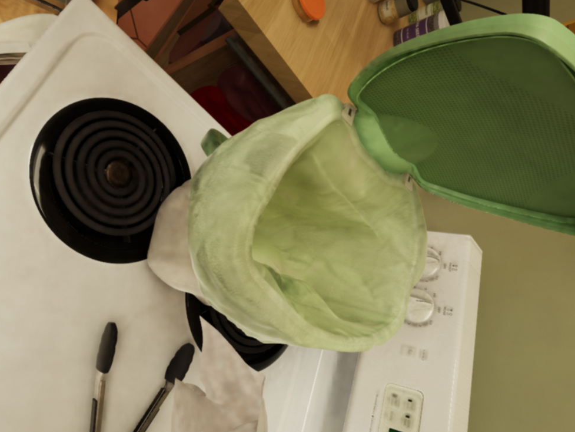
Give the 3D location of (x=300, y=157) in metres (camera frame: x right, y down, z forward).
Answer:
(0.012, -0.059, 0.385)

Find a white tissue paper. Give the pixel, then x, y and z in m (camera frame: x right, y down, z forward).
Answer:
(225, 421), at (-0.032, 0.104, 0.191)

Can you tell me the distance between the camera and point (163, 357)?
0.458 meters

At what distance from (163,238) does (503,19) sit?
0.348 metres

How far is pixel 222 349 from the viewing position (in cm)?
18.5

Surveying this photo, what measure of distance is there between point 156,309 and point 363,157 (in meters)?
0.300

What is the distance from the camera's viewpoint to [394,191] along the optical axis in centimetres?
44.7

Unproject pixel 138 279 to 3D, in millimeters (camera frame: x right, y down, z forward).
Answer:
(-177, 75, 442)

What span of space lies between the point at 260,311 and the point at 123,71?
33.8cm

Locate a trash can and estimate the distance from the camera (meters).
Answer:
(477,126), 0.343 meters

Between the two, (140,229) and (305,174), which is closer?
(305,174)

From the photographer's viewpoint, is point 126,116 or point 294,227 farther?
point 294,227

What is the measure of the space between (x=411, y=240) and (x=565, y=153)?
182 mm

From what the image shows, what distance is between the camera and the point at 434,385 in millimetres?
527

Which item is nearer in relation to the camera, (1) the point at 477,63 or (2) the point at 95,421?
(1) the point at 477,63

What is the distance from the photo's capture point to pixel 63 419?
369 millimetres

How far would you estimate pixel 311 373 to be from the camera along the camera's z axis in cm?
66.3

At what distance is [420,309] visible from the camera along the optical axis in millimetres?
575

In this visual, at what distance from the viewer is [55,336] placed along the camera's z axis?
0.369m
